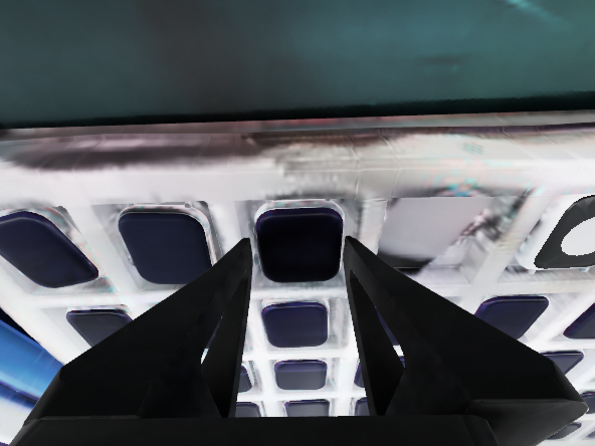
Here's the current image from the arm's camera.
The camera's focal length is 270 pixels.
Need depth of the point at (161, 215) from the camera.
10.6 cm.
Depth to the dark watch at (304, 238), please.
11.0 cm.
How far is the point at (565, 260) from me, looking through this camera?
11.5 cm.
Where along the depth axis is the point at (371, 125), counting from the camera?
12.7 cm.
